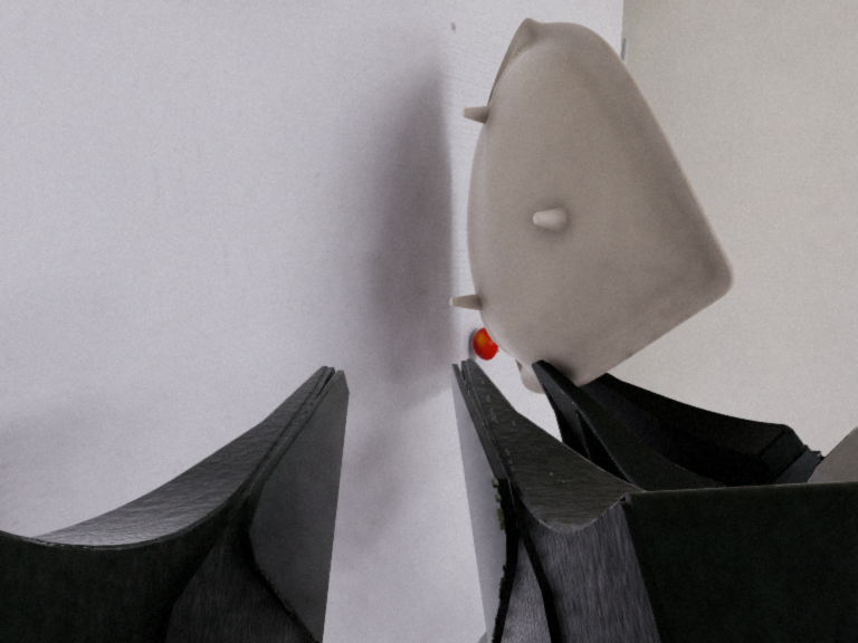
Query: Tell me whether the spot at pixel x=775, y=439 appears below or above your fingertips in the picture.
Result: Below
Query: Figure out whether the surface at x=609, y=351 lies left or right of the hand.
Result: Right
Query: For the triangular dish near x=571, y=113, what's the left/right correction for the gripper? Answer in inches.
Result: 3.0 in to the right
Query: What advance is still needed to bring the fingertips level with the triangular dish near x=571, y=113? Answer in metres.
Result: 0.164 m
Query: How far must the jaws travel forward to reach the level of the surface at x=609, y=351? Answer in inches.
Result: 3.1 in
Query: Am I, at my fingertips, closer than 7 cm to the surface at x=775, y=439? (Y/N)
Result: N
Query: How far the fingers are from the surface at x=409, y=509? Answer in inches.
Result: 12.7 in
